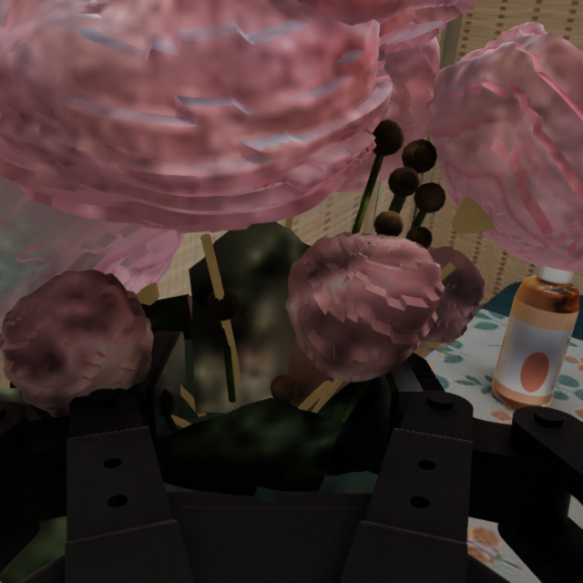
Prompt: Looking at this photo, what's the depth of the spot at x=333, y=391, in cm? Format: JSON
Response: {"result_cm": 15.1}

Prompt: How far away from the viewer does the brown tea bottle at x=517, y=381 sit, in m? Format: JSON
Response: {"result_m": 0.680}

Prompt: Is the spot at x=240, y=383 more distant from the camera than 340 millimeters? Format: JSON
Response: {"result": false}

